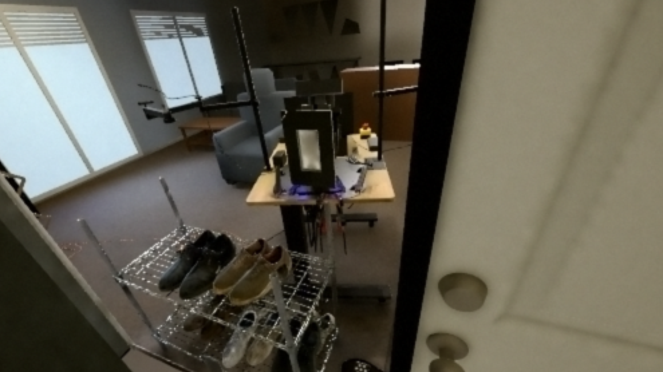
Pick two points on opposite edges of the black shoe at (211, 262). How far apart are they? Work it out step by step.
Actual size ≈ 29.6 cm
Endpoints: (184, 299), (230, 239)
Size in the image = √((230 - 184)² + (299 - 239)²) = 76 px
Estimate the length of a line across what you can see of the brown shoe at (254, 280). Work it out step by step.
Actual size ≈ 27.3 cm
Endpoints: (230, 299), (289, 255)
Size in the image = √((289 - 230)² + (299 - 255)²) = 74 px
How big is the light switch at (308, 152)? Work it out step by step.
Actual size ≈ 12.0 cm
Endpoints: (306, 111), (310, 185)
Size in the image = √((310 - 306)² + (185 - 111)²) = 74 px
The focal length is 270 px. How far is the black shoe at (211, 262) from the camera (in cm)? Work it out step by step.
Distance = focal length · actual size / size in the image = 270 · 29.6 / 76 = 105.2 cm
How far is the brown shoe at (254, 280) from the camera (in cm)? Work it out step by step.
Distance = focal length · actual size / size in the image = 270 · 27.3 / 74 = 99.6 cm
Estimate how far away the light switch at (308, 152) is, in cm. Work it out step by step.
Distance = focal length · actual size / size in the image = 270 · 12.0 / 74 = 43.8 cm
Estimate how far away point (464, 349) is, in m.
0.435
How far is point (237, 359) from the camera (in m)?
1.235
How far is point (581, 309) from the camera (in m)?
0.333
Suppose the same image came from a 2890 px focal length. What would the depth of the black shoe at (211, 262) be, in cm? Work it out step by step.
Distance = focal length · actual size / size in the image = 2890 · 29.6 / 76 = 1125.6 cm
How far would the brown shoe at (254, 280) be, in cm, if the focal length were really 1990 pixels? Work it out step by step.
Distance = focal length · actual size / size in the image = 1990 · 27.3 / 74 = 734.1 cm
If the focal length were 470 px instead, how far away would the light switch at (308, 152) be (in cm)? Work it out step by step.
Distance = focal length · actual size / size in the image = 470 · 12.0 / 74 = 76.2 cm
